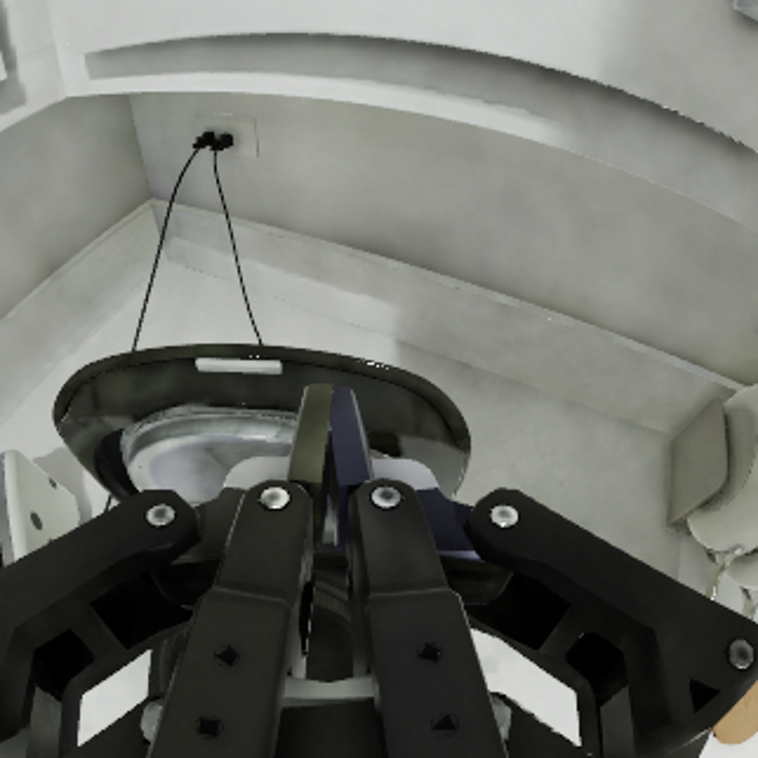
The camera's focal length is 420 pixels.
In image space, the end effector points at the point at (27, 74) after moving up.
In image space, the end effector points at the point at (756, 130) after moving up.
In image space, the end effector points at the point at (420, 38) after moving up.
